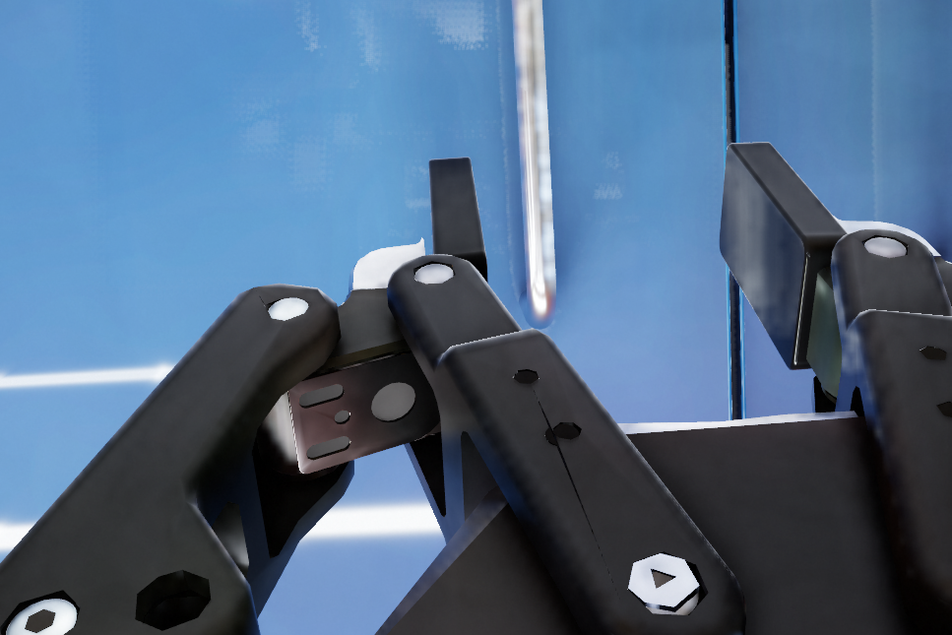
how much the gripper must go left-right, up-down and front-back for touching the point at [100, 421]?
4.5 inches to the left, 3.6 inches down, 2.2 inches forward
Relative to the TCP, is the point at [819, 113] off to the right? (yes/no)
Yes
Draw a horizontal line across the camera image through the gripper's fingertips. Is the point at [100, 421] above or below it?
Below
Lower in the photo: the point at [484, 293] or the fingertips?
The point at [484, 293]
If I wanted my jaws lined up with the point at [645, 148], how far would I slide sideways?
1.1 inches to the right
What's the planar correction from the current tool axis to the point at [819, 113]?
2.9 inches to the right, 0.6 inches down
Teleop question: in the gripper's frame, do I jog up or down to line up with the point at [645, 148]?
Down
